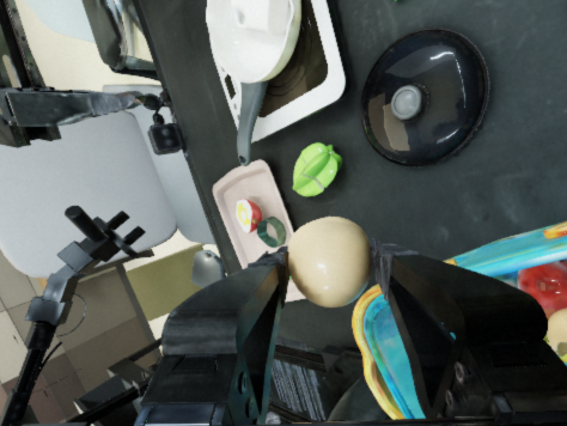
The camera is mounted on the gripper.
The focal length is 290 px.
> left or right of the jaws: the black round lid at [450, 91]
Right
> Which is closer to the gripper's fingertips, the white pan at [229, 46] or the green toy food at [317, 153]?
The green toy food
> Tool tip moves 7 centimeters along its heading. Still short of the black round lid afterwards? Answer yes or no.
Yes
